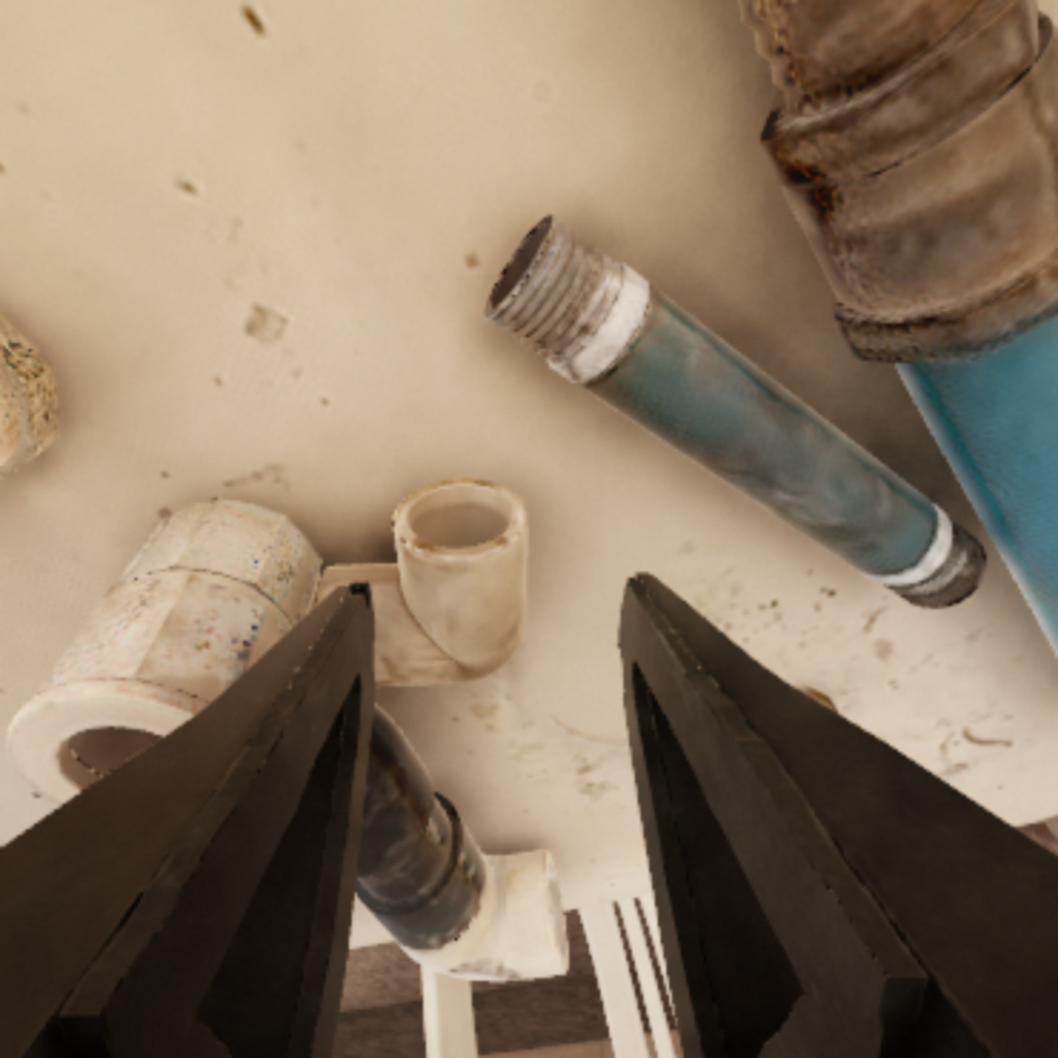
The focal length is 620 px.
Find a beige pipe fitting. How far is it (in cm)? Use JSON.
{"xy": [273, 567], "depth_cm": 12.9}
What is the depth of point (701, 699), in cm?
6.2
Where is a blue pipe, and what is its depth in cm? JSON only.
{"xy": [967, 147], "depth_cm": 7.3}
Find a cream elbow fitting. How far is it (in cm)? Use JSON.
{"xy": [476, 587], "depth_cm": 11.9}
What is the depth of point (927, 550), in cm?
12.7
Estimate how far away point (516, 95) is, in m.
0.099
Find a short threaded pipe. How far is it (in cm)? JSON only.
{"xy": [576, 290], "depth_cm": 9.6}
